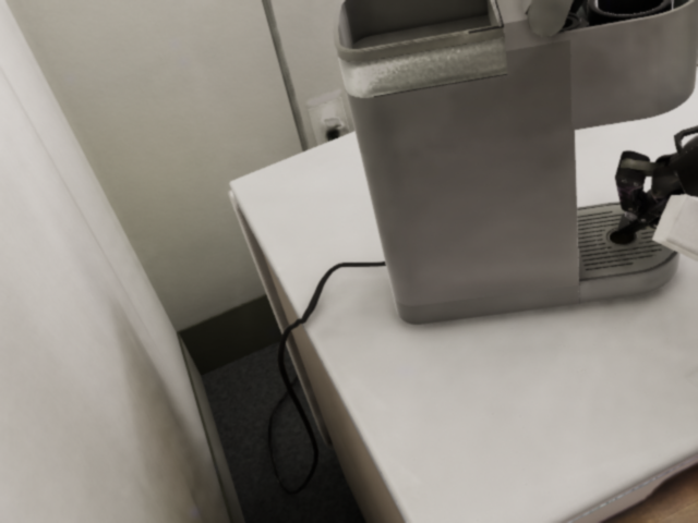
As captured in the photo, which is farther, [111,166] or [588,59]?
[111,166]

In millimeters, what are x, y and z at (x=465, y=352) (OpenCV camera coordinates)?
(107, 84, 714)

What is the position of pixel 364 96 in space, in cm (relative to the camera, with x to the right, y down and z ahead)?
(1.2, -12.5, 58.6)

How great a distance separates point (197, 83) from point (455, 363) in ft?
2.693

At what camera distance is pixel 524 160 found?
620 mm

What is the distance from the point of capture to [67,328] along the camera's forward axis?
70.3 centimetres

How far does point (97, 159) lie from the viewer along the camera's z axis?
1340 millimetres

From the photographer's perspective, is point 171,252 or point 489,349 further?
point 171,252

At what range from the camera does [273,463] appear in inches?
57.94

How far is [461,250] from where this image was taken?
2.241ft

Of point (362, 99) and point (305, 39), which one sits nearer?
point (362, 99)

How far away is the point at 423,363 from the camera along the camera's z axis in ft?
2.345

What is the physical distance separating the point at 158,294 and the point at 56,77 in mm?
484

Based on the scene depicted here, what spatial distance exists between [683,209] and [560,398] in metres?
0.200

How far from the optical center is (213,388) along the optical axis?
5.486 ft

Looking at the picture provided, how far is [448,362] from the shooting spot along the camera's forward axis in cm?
71.0

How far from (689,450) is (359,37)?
425mm
